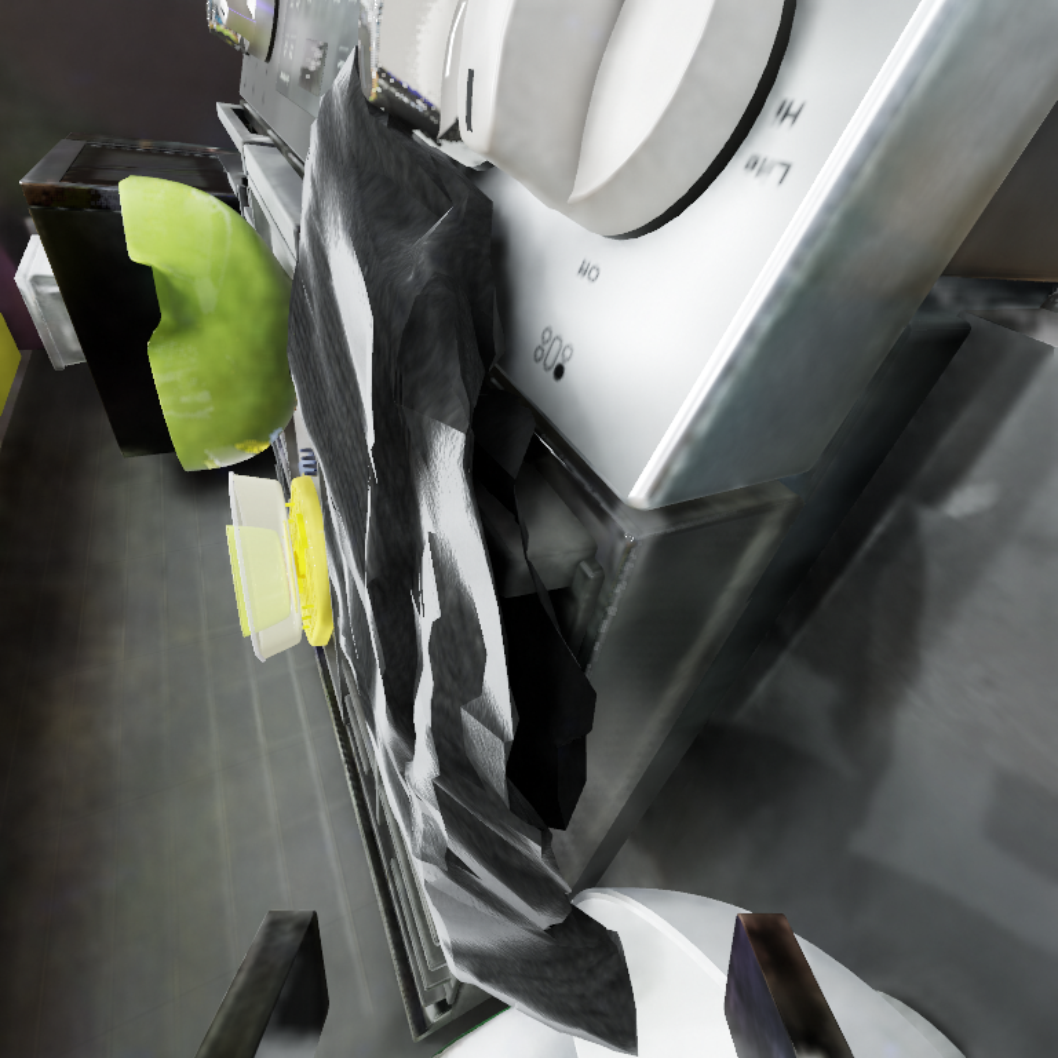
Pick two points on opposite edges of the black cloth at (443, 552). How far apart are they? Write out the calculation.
Real size ≈ 31.4 cm
Edge pixels: (341, 67), (543, 1023)
Apparent size = √((543 − 341)² + (1023 − 67)²) = 977 px
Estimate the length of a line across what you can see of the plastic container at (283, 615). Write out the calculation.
Real size ≈ 16.8 cm
Edge pixels: (257, 478), (284, 650)
Apparent size = √((284 − 257)² + (650 − 478)²) = 174 px
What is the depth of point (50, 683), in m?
0.650
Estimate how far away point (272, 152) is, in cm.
40.7
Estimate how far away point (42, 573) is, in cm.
76.8
